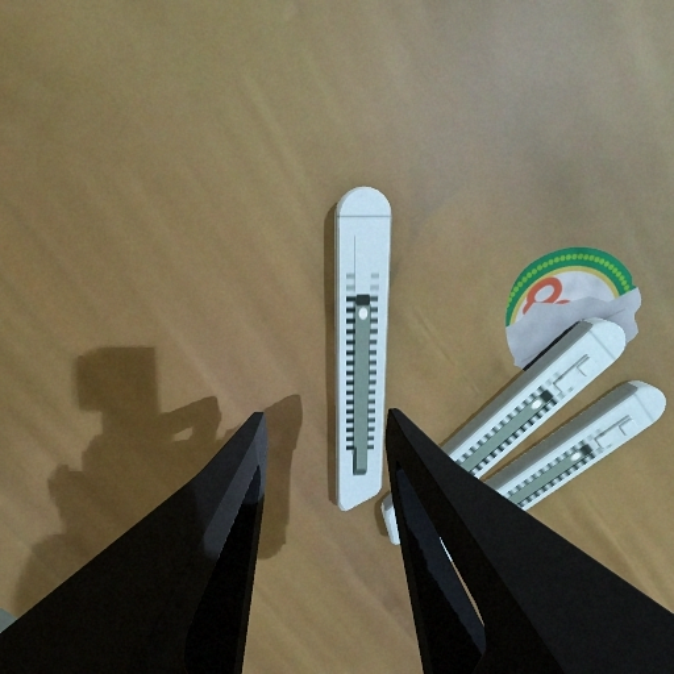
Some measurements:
(1) In gripper-forward terms, how far away is the white utility knife at (365, 387) from the tips? Reply in plain English.
Solution: About 1.9in.
(2) State the lateral offset of the spot at pixel (515, 312) with respect to the gripper tips. Reply in plain English.
Solution: Just about 3.6in right.
(3) How far is it from the fingertips to the spot at pixel (381, 328)? Reply in plain English.
Solution: Distance is 2.4in.
